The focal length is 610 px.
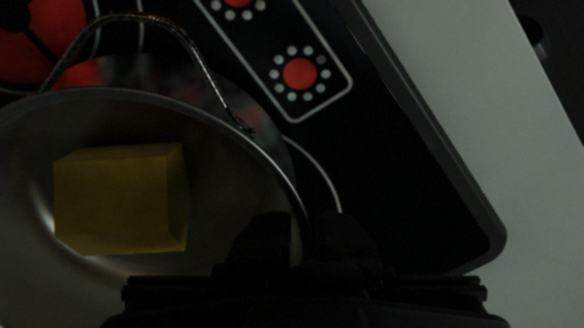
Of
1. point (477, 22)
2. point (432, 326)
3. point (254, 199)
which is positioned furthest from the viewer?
point (254, 199)

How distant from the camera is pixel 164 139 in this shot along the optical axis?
0.761 feet

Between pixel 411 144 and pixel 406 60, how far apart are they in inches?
1.29

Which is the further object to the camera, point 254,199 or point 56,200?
point 254,199

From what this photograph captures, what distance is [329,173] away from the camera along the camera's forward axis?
241mm

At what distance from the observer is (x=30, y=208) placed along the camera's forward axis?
242 mm

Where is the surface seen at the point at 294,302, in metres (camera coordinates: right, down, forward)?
(0.001, 0.033, 0.146)

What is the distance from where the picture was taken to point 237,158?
0.24 m

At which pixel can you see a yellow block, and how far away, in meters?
(100, 186), 0.205 meters

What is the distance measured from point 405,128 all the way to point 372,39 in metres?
0.04

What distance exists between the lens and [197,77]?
19.7 cm

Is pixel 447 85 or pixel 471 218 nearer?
pixel 447 85

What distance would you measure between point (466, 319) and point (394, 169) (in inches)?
3.92

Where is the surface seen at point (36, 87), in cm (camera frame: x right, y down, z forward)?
(-9.3, -2.8, 22.2)

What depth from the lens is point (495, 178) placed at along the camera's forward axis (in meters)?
0.25

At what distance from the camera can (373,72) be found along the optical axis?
0.720ft

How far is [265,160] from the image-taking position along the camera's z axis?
0.18 metres

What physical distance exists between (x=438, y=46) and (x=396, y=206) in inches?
2.63
